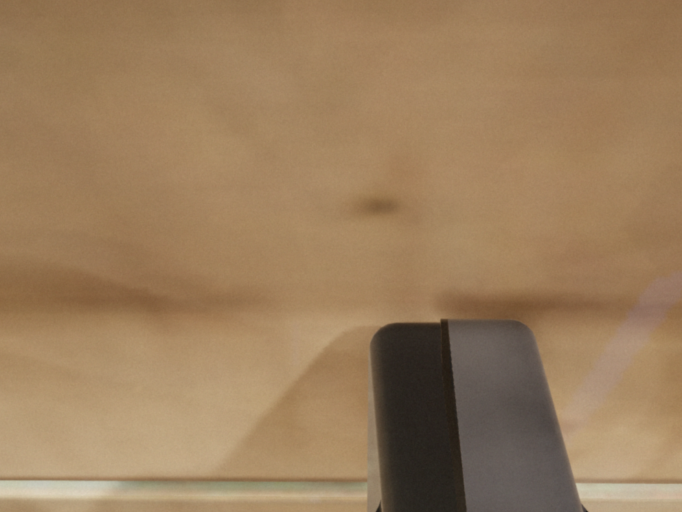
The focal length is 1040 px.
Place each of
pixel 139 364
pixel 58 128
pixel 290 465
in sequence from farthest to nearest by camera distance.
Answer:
pixel 290 465, pixel 139 364, pixel 58 128

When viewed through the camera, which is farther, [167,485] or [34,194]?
[167,485]

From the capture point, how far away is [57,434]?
0.368ft

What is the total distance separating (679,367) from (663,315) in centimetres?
1.2

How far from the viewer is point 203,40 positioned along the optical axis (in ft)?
0.174

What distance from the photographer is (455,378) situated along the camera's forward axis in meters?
0.066

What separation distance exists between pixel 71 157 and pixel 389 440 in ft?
0.083

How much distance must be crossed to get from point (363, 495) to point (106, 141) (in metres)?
0.082

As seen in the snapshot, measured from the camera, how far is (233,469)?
0.124 meters

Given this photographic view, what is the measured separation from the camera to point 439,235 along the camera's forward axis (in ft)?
0.235

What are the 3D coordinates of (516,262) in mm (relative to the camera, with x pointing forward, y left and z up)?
(75, -13, 0)

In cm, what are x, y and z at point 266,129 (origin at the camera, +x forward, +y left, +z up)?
(6.0, 0.4, 0.7)

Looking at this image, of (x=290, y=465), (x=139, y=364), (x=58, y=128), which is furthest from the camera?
(x=290, y=465)

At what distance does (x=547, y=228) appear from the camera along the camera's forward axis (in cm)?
7.0

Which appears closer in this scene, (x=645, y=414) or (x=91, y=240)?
(x=91, y=240)

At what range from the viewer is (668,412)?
0.342ft

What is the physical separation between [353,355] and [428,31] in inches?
1.73

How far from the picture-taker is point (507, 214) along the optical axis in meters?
0.069

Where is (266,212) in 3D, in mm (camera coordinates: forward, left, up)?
(69, 5, 3)

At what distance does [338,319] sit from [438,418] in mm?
24

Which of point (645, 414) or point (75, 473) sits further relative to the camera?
point (75, 473)

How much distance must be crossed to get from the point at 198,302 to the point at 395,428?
26mm

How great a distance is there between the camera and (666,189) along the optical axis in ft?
0.216
